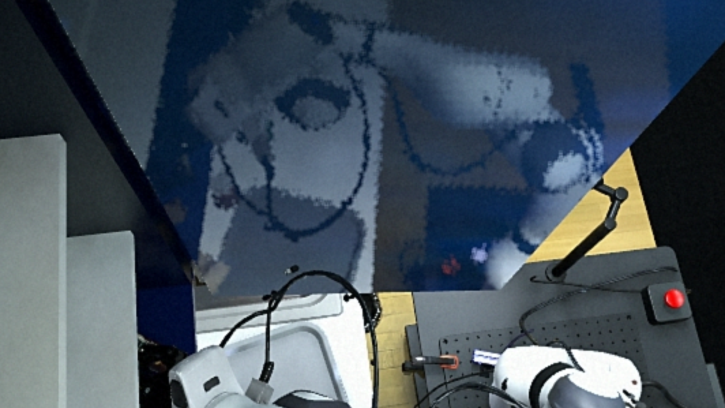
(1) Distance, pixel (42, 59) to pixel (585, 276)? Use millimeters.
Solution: 1545
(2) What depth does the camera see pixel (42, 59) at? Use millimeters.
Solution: 522
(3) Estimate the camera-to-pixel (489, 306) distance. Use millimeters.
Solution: 1821
